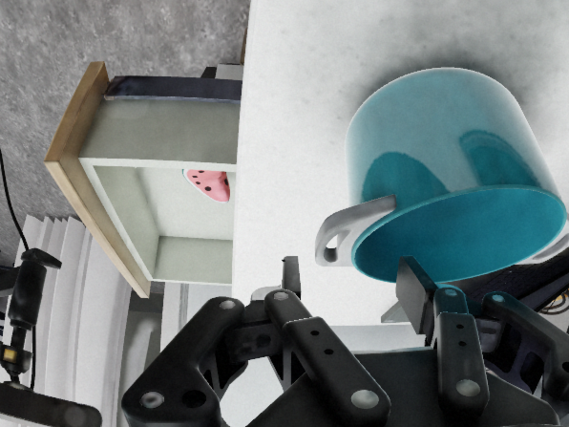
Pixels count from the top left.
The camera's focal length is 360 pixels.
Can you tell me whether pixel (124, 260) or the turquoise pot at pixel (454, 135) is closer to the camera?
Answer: The turquoise pot at pixel (454, 135)
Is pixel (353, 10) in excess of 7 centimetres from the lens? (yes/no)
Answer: Yes
